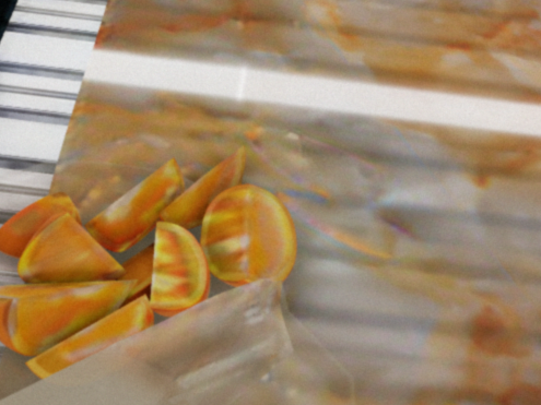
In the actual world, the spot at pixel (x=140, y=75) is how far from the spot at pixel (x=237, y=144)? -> roughly 0.090 m
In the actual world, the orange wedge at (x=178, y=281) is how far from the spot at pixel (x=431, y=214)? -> roughly 0.169 m
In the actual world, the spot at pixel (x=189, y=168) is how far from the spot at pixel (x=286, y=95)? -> roughly 0.092 m
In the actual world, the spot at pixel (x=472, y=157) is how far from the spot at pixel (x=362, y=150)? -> roughly 0.073 m
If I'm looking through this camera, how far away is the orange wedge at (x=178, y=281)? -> roughly 0.439 m
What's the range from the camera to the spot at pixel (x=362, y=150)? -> roughly 0.543 m
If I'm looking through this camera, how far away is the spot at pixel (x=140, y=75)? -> roughly 0.571 m
